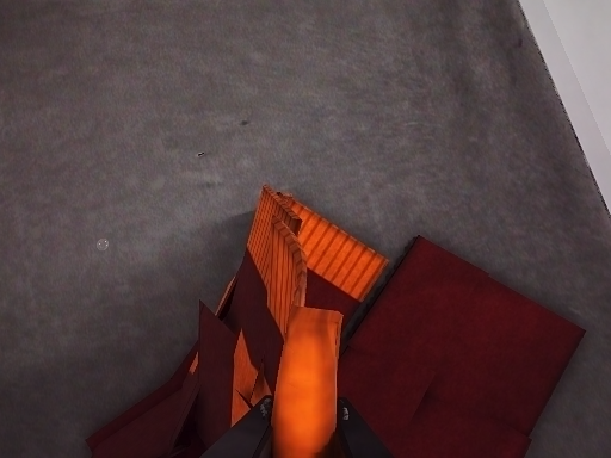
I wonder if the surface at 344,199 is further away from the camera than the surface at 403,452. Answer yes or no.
yes

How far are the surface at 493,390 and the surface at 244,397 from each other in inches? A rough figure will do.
8 inches

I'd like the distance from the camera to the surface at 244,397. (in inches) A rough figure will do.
8 inches

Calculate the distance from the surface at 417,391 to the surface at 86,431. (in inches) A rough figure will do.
9 inches

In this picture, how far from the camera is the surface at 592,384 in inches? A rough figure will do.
13 inches

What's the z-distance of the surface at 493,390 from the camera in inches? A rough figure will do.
13 inches

